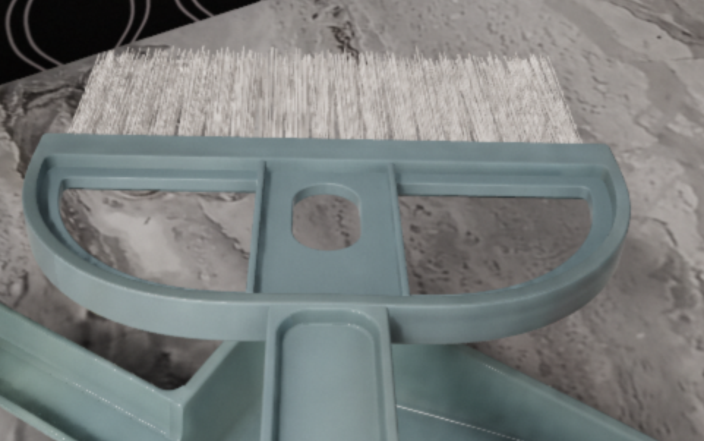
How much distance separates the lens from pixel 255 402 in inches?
8.94

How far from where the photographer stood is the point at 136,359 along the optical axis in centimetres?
24.5

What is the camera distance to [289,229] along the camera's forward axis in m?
0.154

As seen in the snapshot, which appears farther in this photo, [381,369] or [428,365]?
[428,365]

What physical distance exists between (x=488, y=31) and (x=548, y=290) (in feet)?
0.821

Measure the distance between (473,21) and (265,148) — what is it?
23.1 cm

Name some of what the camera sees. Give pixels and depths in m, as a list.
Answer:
- light blue brush (332, 343): 0.133 m

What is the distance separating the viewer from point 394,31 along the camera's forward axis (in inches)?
14.71

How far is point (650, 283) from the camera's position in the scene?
26.9cm

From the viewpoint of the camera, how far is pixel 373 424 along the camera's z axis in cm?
12.1

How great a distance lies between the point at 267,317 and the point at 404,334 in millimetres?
21

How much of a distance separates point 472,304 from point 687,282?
6.05 inches

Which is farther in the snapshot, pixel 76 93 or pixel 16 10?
pixel 16 10

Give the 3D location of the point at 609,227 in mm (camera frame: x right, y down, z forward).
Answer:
(43, 1, 159)

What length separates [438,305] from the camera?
13.6 centimetres

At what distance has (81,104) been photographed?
18.7cm

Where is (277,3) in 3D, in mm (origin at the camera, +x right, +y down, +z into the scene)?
(-32, -92, 391)

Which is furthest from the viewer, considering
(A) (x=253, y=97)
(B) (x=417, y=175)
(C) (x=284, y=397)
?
(A) (x=253, y=97)
